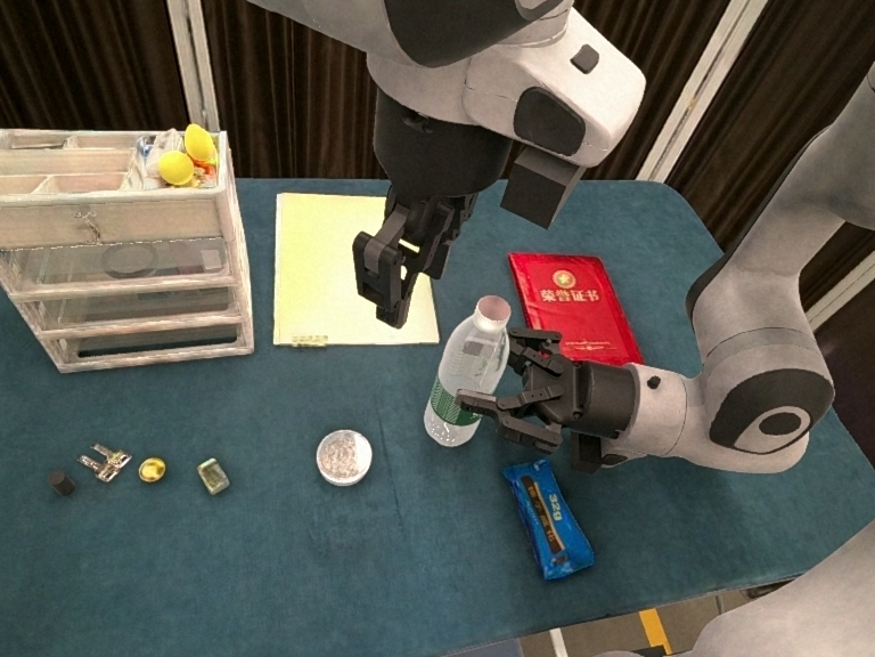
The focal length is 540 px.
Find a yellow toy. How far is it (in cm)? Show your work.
Position in the image: (201, 145)
Edge pixels: (198, 125), (198, 160)
Size in pixels = 160 - 125 = 35 px
Actual size: about 3.5 cm
Depth = focal length * actual size / size in pixels = 540 * 3.5 / 35 = 54.0 cm
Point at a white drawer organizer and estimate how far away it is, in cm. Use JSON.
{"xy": [92, 218], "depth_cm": 48.0}
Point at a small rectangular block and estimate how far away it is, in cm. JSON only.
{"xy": [211, 480], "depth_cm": 55.1}
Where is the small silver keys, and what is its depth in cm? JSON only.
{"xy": [112, 455], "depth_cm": 56.4}
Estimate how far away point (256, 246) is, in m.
0.779
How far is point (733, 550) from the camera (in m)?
0.617
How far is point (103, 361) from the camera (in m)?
0.619
